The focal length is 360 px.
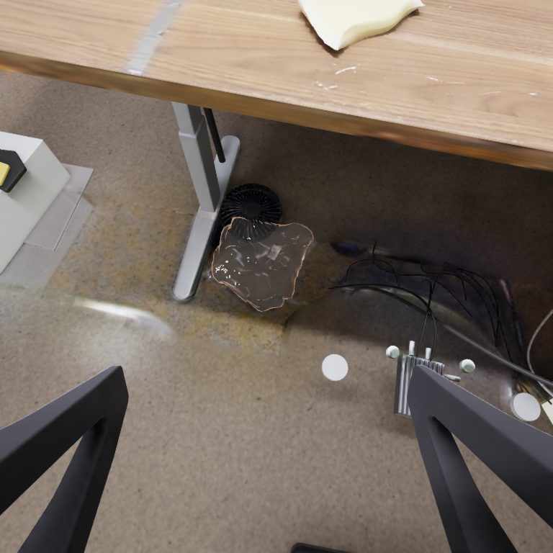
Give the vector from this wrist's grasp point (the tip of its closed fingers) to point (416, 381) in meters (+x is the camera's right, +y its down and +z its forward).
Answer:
(0.045, -0.001, -0.004)

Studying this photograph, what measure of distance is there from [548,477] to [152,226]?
1.313 meters

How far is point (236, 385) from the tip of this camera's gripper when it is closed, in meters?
1.002

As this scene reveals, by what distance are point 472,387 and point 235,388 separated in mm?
703

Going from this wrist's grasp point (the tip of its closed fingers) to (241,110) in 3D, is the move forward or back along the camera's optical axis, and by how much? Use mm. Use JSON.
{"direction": "forward", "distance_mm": 235}

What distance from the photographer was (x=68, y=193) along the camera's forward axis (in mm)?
1304

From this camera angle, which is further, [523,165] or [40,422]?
[523,165]

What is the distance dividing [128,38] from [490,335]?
120.7cm

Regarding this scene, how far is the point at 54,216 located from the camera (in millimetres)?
1266

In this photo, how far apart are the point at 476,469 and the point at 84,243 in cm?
137.8

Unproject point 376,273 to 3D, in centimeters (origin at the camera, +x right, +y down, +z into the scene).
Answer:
(33.3, -0.8, 121.5)

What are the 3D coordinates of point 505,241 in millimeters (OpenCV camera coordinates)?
(802, -122, 1273)

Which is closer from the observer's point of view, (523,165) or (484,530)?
(484,530)

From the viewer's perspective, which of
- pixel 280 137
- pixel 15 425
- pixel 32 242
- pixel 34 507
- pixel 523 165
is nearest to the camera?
pixel 15 425

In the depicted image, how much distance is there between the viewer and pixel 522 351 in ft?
3.687

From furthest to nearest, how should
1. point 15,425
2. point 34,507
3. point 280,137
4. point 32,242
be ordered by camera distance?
point 280,137, point 32,242, point 34,507, point 15,425

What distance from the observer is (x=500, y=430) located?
2.89 inches

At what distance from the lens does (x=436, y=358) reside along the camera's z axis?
1.111 metres

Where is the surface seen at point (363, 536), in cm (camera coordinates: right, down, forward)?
(22.4, 66.4, 93.2)

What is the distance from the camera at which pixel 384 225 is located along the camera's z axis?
1.288m

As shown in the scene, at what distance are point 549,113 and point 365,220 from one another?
967mm

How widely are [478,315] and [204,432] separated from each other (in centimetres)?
91.4

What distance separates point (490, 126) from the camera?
12.72 inches

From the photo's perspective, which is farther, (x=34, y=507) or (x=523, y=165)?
(x=34, y=507)

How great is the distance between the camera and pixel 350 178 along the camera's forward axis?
1.362m

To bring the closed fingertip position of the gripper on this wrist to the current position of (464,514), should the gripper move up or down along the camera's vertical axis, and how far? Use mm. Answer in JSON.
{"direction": "down", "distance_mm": 25}

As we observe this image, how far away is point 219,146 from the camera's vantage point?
1.274 m
